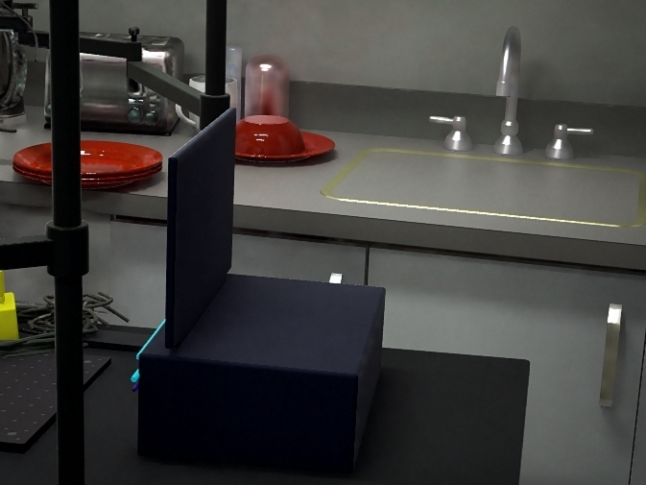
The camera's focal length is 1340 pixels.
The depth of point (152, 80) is 2.05 metres.
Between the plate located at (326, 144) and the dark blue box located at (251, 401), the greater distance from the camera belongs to the plate.
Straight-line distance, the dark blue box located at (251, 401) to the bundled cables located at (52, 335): 0.45 metres.
